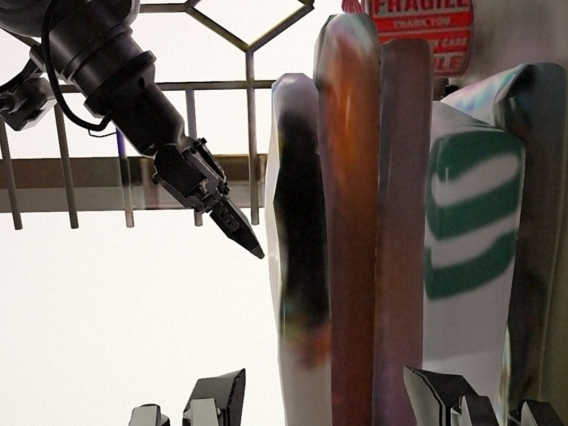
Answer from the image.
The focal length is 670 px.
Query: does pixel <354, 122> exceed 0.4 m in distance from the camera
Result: No
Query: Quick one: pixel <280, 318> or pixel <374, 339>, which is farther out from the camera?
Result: Pixel <374, 339>
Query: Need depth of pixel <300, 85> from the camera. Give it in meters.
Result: Around 0.34 m
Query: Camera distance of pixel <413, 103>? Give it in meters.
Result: Around 0.33 m
